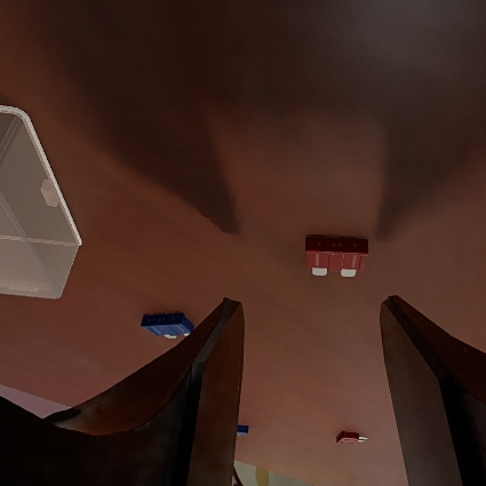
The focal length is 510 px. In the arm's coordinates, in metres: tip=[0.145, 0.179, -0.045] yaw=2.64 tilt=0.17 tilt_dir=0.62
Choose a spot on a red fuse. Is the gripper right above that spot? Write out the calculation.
Red fuse: pixel (331, 252)
Going straight down, the gripper lands at: (311, 229)
Offset right in the picture ≈ 0.006 m
Offset up in the picture ≈ -0.005 m
Picture right, in the arm's axes = (cos(yaw), sin(yaw)) = (cos(2.64), sin(2.64)) = (-0.877, 0.481)
Picture up, in the arm's axes = (-sin(yaw), cos(yaw)) = (-0.481, -0.877)
Move = offset right × picture right + offset up × picture up = 0.006 × (-0.877, 0.481) + (-0.005) × (-0.481, -0.877) = (-0.003, 0.007) m
Target = tip + move = (0.145, 0.179) + (-0.003, 0.007) = (0.142, 0.186) m
Length of the move = √((-0.003)² + 0.007²) = 0.008 m
Lined up (within 0.02 m)? 0.008 < 0.02, so yes
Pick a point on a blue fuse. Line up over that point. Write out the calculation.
Blue fuse: pixel (157, 325)
Going straight down, the gripper lands at: (311, 229)
Offset right in the picture ≈ -0.064 m
Offset up in the picture ≈ -0.068 m
Picture right, in the arm's axes = (cos(yaw), sin(yaw)) = (cos(2.64), sin(2.64)) = (-0.877, 0.481)
Picture up, in the arm's axes = (-sin(yaw), cos(yaw)) = (-0.481, -0.877)
Move = offset right × picture right + offset up × picture up = -0.064 × (-0.877, 0.481) + (-0.068) × (-0.481, -0.877) = (0.089, 0.029) m
Target = tip + move = (0.145, 0.179) + (0.089, 0.029) = (0.234, 0.208) m
Length of the move = √(0.089² + 0.029²) = 0.094 m
Lined up already (within 0.02 m)? 0.094 ≥ 0.02, so no
